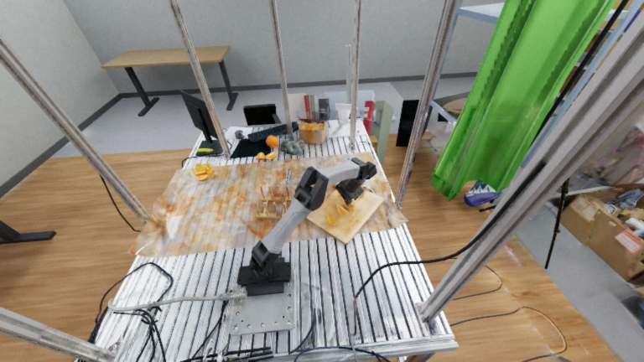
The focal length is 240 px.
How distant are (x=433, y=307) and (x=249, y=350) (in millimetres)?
592

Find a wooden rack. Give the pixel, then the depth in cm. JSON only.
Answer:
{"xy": [267, 215], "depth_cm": 116.2}

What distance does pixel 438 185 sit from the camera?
2081 millimetres

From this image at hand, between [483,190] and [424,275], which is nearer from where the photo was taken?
[424,275]

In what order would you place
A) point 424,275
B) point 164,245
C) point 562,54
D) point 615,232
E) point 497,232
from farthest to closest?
point 615,232 → point 562,54 → point 164,245 → point 424,275 → point 497,232

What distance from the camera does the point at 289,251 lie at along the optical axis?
3.448ft

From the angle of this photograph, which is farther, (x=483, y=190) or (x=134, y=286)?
(x=483, y=190)

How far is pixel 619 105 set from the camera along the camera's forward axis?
0.908 feet

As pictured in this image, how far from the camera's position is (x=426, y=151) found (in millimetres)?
2783

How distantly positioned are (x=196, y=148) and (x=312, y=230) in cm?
105.1

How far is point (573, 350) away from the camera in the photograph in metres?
1.369

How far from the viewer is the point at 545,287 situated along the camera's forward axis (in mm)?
1630

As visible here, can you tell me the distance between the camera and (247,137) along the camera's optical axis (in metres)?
1.714

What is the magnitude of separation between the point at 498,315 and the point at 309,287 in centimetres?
135.7

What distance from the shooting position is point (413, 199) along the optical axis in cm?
224.0

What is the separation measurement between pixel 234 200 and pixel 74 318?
142.4 cm

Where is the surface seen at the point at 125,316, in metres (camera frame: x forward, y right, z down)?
(0.865, -0.704, 0.485)

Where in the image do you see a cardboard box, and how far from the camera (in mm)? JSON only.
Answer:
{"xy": [314, 132], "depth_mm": 1572}

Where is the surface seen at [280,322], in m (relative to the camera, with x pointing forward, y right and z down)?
(0.823, -0.141, 0.481)

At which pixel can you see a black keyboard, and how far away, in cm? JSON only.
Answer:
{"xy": [276, 132], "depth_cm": 170.3}
